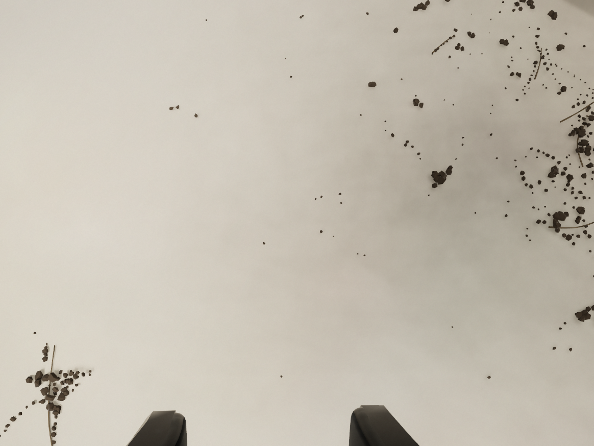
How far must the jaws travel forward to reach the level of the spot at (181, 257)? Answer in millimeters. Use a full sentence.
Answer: In the gripper's forward direction, the gap from the tips to the spot at (181, 257) measures 118 mm.
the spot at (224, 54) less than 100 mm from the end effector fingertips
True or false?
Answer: false
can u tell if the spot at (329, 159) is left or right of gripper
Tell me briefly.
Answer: The spot at (329, 159) lies to the gripper's right.
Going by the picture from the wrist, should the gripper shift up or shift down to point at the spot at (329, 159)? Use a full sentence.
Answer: Judging by the wrist camera, the tool tip reaches alignment with the spot at (329, 159) by moving up.
